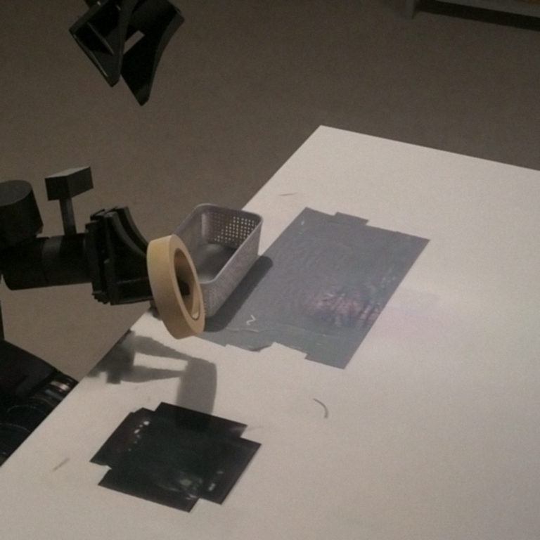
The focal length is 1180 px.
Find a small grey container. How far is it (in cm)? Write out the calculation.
Location: (214, 256)
Edge pixels: (178, 225), (244, 276)
Apparent span = √((244 − 178)² + (276 − 225)²) = 83 px
True span ≈ 10.6 cm
Depth = focal length × true span / apparent span = 1180 × 10.6 / 83 = 150.7 cm
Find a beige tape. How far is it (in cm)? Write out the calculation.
Location: (190, 308)
Edge pixels: (162, 237), (188, 336)
Apparent span = √((188 − 162)² + (336 − 237)²) = 102 px
True span ≈ 10.8 cm
Depth = focal length × true span / apparent span = 1180 × 10.8 / 102 = 124.9 cm
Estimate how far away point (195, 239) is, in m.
1.544
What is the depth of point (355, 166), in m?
1.770
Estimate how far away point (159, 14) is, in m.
1.407
